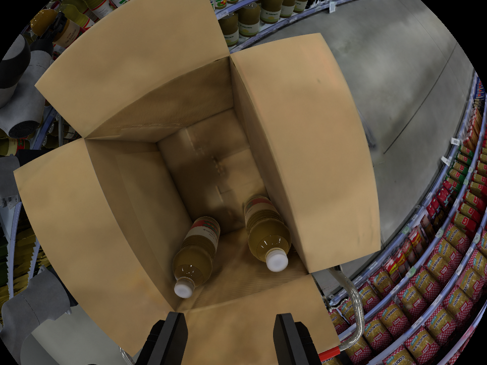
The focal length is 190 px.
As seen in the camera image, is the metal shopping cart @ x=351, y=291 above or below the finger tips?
In the camera image, the metal shopping cart @ x=351, y=291 is above the finger tips.

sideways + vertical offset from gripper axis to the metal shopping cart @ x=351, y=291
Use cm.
The sideways and vertical offset from the gripper's axis to the metal shopping cart @ x=351, y=291 is 23.1 cm to the right and 15.3 cm down.

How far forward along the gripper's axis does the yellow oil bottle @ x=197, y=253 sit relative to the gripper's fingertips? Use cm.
Around 23.0 cm to go.

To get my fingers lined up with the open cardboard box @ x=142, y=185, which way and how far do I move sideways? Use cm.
I'd say 18.0 cm to the left.

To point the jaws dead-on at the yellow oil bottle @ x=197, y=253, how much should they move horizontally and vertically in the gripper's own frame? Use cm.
To line the gripper up with the yellow oil bottle @ x=197, y=253 in its own frame, it should move 6.6 cm to the left and 7.8 cm down.

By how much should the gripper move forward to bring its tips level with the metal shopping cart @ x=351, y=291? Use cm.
18.3 cm or so.

